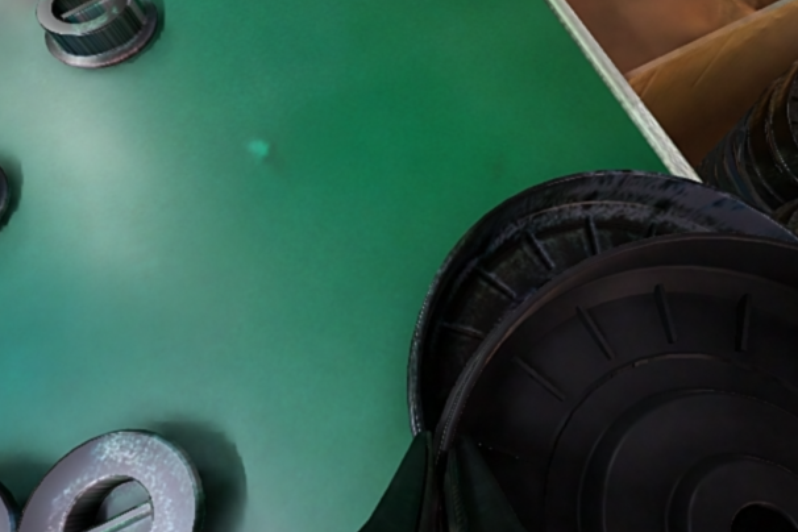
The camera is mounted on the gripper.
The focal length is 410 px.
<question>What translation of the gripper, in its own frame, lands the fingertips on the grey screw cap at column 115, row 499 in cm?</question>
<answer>left: 11.3 / down: 5.2 / forward: 2.8</answer>
